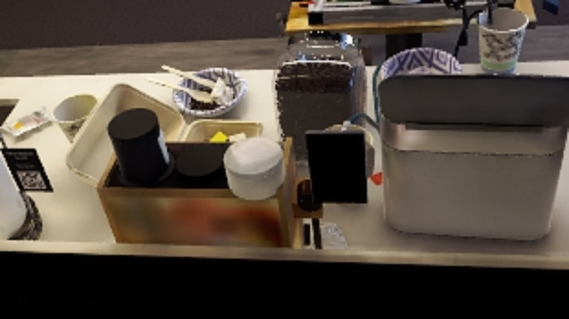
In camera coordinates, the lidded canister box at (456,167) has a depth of 0.984 m.
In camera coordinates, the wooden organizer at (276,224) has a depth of 0.944 m.
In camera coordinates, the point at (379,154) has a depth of 1.235 m.
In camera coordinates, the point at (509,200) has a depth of 1.006 m.
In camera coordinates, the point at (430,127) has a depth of 0.943 m.
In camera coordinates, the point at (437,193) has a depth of 1.022 m.
